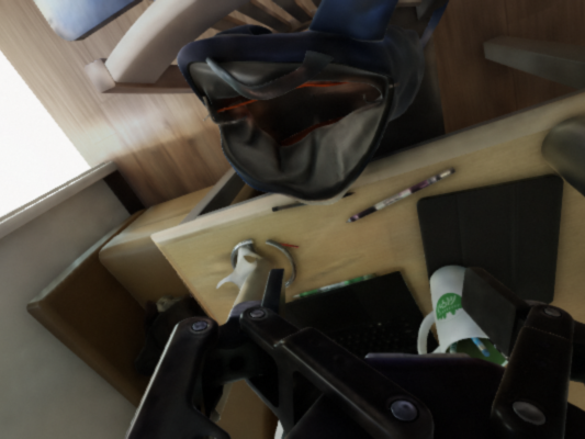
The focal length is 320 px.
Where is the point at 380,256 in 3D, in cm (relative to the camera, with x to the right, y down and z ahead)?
(16.0, 6.7, 57.4)

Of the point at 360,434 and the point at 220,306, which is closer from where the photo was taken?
the point at 360,434

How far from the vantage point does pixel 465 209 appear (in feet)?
1.571

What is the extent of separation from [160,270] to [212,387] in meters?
1.159

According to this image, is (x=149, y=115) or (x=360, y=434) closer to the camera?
(x=360, y=434)

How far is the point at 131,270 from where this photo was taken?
1.206 m

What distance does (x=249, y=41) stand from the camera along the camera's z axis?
0.341 m

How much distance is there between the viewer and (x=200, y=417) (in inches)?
2.75

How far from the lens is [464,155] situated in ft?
1.482

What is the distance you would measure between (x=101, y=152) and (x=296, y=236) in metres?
1.336

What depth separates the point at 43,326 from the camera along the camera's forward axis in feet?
3.607

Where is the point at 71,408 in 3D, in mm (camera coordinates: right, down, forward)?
(-767, 658, 1111)

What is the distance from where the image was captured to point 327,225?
1.842 ft

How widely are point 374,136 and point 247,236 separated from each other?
31.3 cm

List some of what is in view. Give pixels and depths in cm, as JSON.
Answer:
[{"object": "dark backpack", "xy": [311, 124], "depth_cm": 57.1}, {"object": "mottled pen", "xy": [447, 171], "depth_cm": 46.1}, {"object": "black rectangular slab", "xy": [518, 244], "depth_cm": 49.3}]

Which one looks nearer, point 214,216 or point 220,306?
point 214,216

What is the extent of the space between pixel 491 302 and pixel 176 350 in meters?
0.121

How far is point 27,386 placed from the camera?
101.9cm
